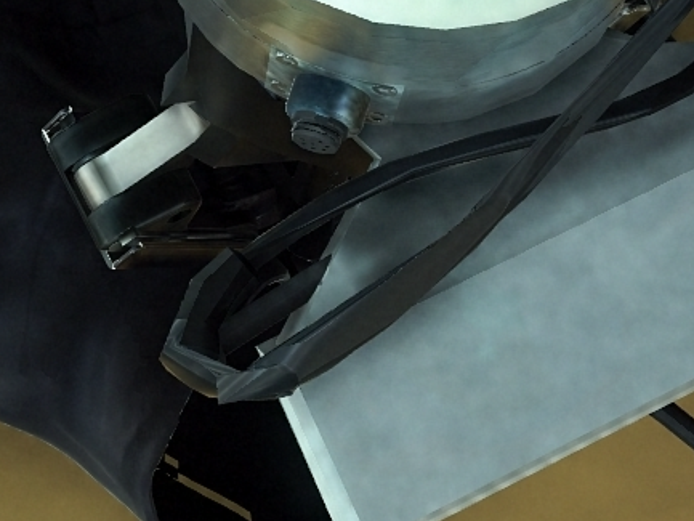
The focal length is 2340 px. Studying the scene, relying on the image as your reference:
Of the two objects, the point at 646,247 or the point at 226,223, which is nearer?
the point at 646,247

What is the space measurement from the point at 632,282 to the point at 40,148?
0.19 metres

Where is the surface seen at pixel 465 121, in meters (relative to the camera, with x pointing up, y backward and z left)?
(0.024, -0.399, -0.020)

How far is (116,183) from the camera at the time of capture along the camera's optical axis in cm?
47.9

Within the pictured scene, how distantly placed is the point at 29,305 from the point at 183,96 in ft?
0.27

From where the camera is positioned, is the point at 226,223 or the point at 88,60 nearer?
the point at 226,223

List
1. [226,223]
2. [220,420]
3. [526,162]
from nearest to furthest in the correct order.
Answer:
1. [526,162]
2. [226,223]
3. [220,420]

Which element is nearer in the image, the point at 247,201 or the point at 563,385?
the point at 563,385

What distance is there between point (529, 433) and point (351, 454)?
3.1 cm

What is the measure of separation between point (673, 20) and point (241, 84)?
0.10 meters

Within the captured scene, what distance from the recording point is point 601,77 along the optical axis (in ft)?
1.20

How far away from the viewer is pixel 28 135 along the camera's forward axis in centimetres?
53.7

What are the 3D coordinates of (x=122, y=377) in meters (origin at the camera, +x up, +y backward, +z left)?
(-0.025, -0.505, 0.049)

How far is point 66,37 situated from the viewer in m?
0.59

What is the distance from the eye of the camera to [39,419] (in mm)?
528

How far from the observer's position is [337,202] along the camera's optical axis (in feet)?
1.26

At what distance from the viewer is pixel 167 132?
474mm

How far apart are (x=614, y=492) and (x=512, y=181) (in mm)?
218

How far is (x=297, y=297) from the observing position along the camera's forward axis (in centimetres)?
38.5

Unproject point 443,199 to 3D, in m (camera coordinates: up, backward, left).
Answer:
(0.010, -0.392, -0.016)

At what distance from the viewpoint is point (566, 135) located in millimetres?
368

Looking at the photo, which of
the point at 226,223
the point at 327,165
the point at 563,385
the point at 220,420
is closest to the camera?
the point at 563,385
